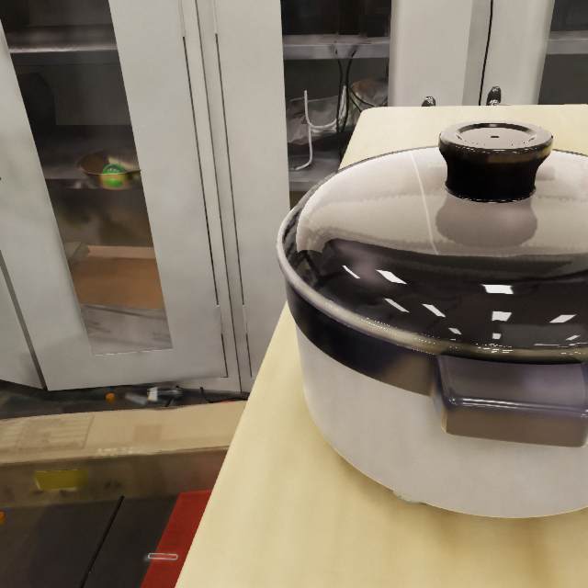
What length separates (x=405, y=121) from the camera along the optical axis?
560 millimetres

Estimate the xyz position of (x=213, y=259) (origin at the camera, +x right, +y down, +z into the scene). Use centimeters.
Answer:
(-17.2, -7.4, 125.6)

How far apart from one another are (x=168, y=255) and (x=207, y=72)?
0.386 m

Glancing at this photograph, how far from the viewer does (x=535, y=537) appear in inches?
6.74

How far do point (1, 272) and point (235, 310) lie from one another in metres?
0.503

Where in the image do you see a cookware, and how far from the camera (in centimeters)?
(437,267), 13.8 centimeters

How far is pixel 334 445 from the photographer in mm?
182

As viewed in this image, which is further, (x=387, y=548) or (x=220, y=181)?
(x=220, y=181)

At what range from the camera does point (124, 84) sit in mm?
1062

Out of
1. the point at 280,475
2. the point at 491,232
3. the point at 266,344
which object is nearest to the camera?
the point at 491,232

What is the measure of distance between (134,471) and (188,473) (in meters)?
0.104

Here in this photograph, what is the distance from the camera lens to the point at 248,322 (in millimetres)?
1330

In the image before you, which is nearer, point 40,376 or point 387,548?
point 387,548

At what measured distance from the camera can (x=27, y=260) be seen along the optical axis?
123.0cm

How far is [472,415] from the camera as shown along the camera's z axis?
0.388 ft

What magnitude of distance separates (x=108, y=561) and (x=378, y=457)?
106.1 cm

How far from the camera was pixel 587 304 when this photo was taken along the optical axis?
128 millimetres

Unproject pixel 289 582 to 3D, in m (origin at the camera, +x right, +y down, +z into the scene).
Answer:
(-0.001, 0.080, 0.164)
